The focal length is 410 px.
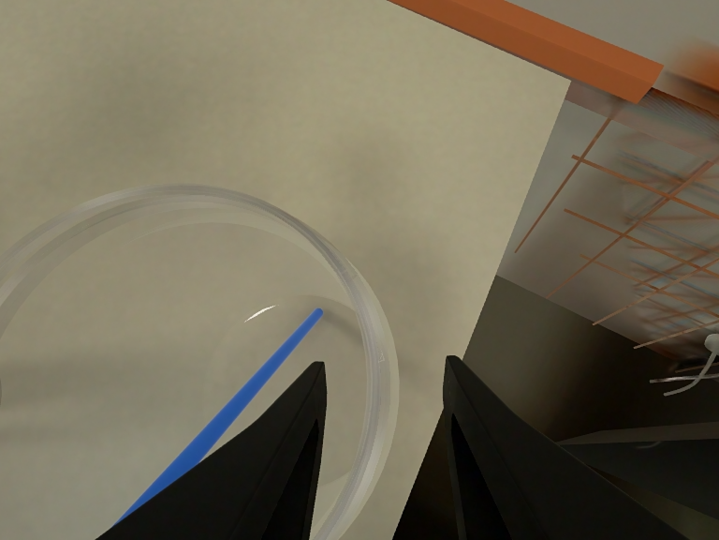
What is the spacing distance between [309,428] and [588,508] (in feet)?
0.192

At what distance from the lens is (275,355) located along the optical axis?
21.6 cm

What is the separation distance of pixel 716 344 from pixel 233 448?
2.831 ft

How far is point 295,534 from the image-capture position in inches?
3.49

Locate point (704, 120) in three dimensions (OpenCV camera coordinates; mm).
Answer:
(305, -132, 334)

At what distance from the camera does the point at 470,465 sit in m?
0.092

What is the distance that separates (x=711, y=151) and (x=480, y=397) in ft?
1.367

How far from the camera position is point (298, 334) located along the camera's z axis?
24.5 cm

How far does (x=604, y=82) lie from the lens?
0.334 metres

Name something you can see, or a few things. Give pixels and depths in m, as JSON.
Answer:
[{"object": "blue straw", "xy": [231, 409], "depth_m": 0.170}]

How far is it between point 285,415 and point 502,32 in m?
0.380

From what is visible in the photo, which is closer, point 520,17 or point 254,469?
point 254,469

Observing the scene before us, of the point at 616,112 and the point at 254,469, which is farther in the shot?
the point at 616,112

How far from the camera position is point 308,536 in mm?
95

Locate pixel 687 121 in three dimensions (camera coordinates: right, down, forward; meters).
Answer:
(0.289, -0.131, 0.335)

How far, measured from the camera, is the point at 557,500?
0.050 m

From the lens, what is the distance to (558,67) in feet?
1.136

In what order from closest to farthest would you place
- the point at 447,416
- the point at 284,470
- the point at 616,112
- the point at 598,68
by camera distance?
the point at 284,470 → the point at 447,416 → the point at 598,68 → the point at 616,112
